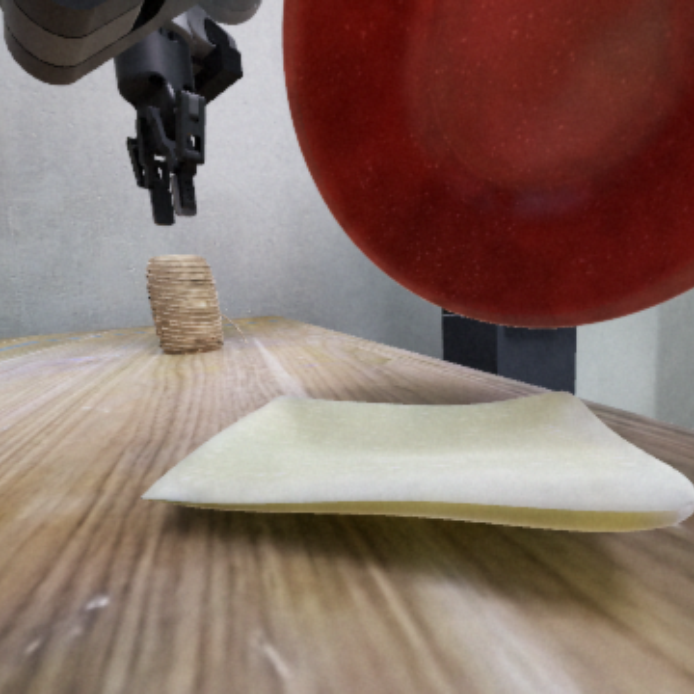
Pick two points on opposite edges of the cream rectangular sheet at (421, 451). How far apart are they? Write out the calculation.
True size ≈ 9.9 cm
Edge pixels: (208, 439), (672, 467)
Size in the image = sqrt((672 - 208)^2 + (467 - 439)^2) = 465 px
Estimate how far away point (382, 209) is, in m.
0.20
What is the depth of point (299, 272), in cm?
105.7
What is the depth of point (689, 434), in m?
0.13
